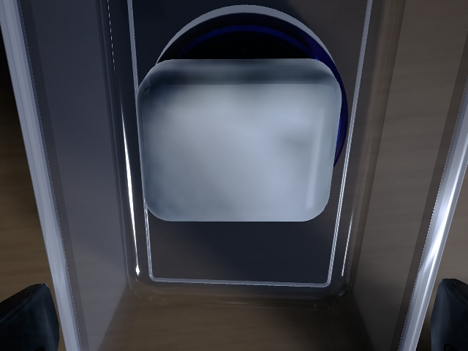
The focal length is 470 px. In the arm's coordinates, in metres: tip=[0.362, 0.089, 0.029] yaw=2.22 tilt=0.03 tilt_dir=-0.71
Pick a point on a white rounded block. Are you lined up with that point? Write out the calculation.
White rounded block: pixel (263, 162)
Going straight down, the gripper lands at: (243, 168)
Offset right in the picture ≈ 0.007 m
Offset up in the picture ≈ 0.002 m
Picture right, in the arm's axes = (cos(yaw), sin(yaw)) = (cos(2.22), sin(2.22)) = (-0.605, 0.797)
Picture up, in the arm's axes = (-sin(yaw), cos(yaw)) = (-0.797, -0.605)
Move = offset right × picture right + offset up × picture up = 0.007 × (-0.605, 0.797) + 0.002 × (-0.797, -0.605) = (-0.006, 0.004) m
New position = tip + move = (0.362, 0.089) + (-0.006, 0.004) = (0.356, 0.093) m
Distance to move = √((-0.006)² + 0.004²) = 0.007 m
Lined up (within 0.02 m)? 0.007 < 0.02, so yes
